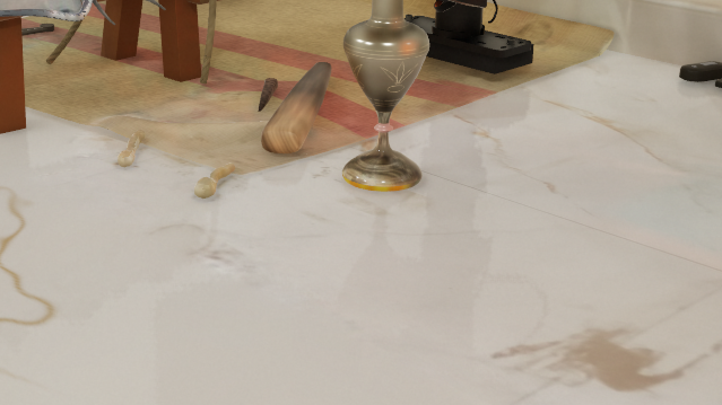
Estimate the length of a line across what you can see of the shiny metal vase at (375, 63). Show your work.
Physical span: about 7.3 cm
Edge pixels: (349, 62), (422, 65)
Apparent span = sqrt((422 - 349)^2 + (65 - 62)^2) = 73 px
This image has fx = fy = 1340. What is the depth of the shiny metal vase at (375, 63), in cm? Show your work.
Distance from the camera = focal length * physical span / apparent span = 1340 * 7.3 / 73 = 134.0 cm
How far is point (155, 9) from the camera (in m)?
2.089
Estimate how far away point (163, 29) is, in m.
1.726
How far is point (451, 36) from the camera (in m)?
1.753
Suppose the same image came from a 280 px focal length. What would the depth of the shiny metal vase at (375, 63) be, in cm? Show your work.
Distance from the camera = focal length * physical span / apparent span = 280 * 7.3 / 73 = 28.0 cm
